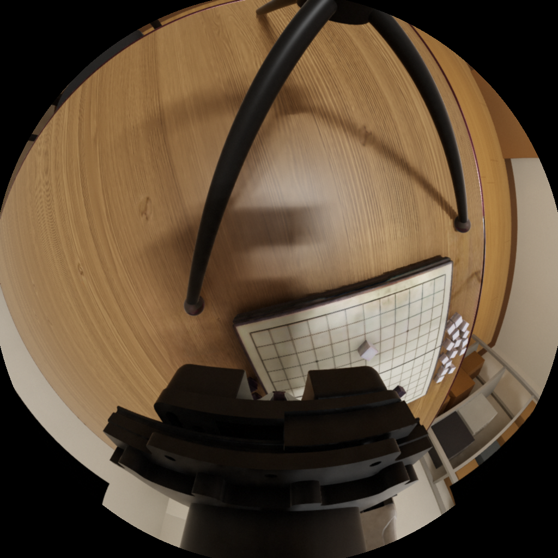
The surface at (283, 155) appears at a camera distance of 11.3 cm.
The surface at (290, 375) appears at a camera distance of 15.3 cm.
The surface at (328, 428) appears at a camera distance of 3.1 cm.
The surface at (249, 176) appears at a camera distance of 11.8 cm.
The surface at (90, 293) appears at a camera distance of 14.4 cm.
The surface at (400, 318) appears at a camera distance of 13.7 cm.
